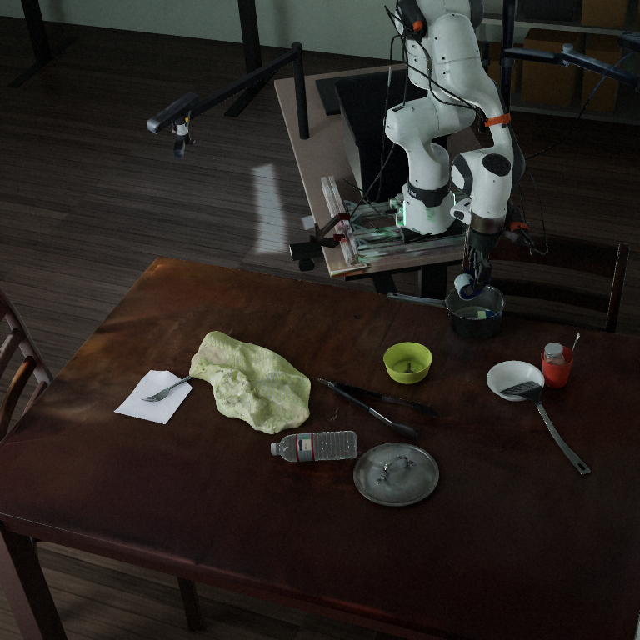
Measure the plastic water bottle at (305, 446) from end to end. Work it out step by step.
Real span ≈ 18.8 cm
Edge pixels: (275, 448), (357, 444)
Span in the image = √((357 - 275)² + (448 - 444)²) = 82 px
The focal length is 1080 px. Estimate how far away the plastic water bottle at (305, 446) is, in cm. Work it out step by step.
Distance = focal length × real span / span in the image = 1080 × 18.8 / 82 = 247.6 cm
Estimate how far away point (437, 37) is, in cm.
253.6
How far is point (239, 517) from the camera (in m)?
2.373
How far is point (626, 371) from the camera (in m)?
2.650
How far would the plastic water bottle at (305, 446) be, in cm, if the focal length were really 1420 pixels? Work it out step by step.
Distance = focal length × real span / span in the image = 1420 × 18.8 / 82 = 325.6 cm
